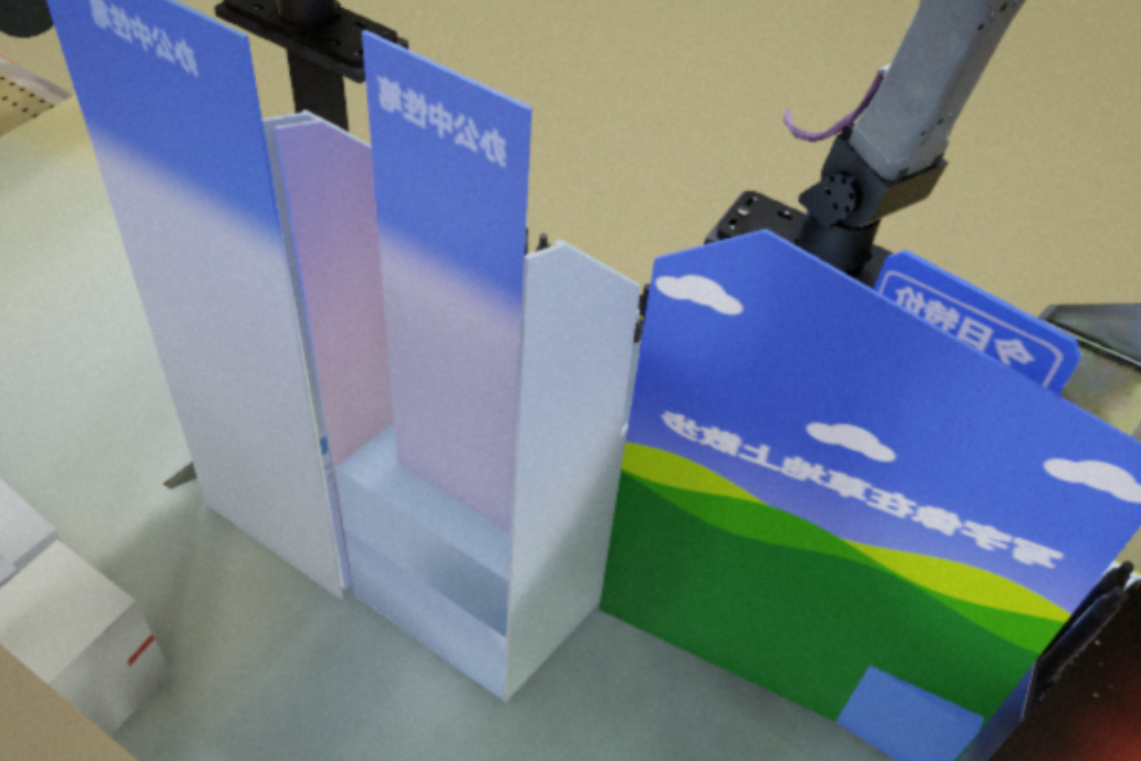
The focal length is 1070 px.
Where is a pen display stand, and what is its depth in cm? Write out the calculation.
Location: (948, 470)
Opposite edges: (637, 370), (1082, 600)
Span in pixels = sqrt((1082 - 637)^2 + (600 - 370)^2) = 501 px
Real span: about 23.4 cm
Distance = focal length * real span / span in pixels = 1070 * 23.4 / 501 = 50.0 cm
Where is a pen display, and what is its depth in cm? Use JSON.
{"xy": [455, 546], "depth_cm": 57.4}
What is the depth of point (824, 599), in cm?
59.3
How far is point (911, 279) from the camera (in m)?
0.47
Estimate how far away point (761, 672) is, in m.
0.67
